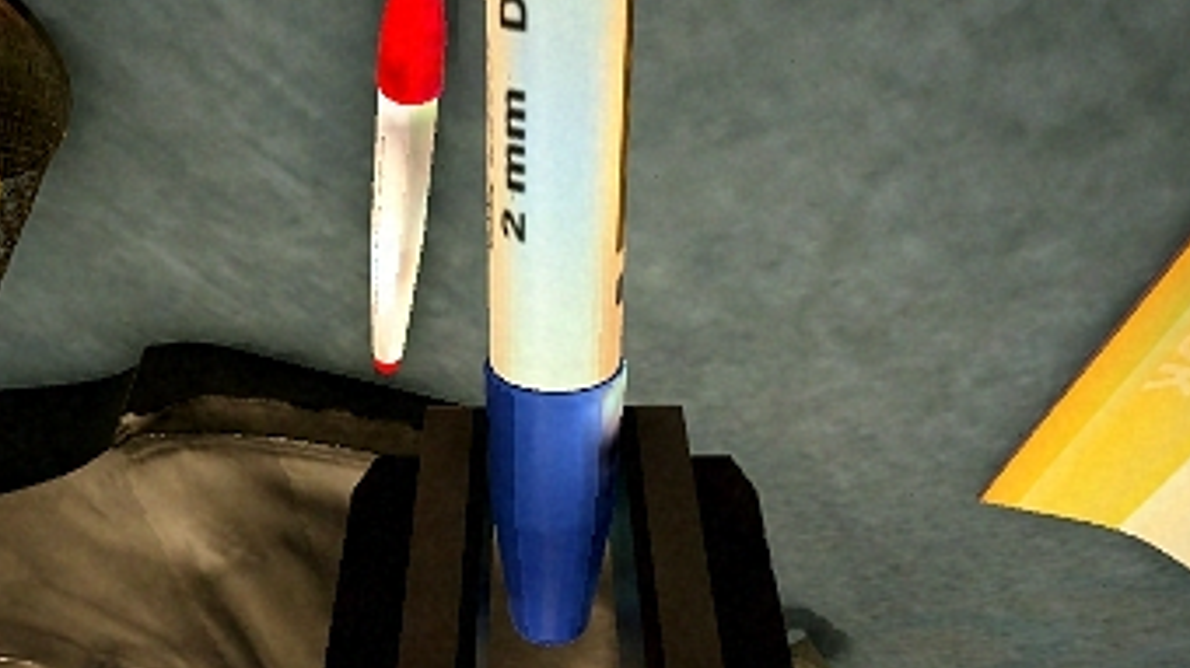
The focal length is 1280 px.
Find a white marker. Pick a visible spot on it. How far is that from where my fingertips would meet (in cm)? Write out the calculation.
Where the fingertips would meet: pixel (553, 511), depth: about 13.6 cm
White marker: pixel (544, 99), depth: about 11.1 cm
Forward = object depth - fingertip depth = 11.1 - 13.6 = -2.5 cm
Right of the fingertips: about -0.1 cm
Down from the fingertips: about -3.8 cm
Distance = sqrt(forward^2 + right^2 + down^2) = sqrt((-2.5)^2 + (-0.1)^2 + (-3.8)^2) = 4.5 cm
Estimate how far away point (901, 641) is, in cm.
52.0
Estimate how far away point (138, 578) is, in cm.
42.2
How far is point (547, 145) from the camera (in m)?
0.113
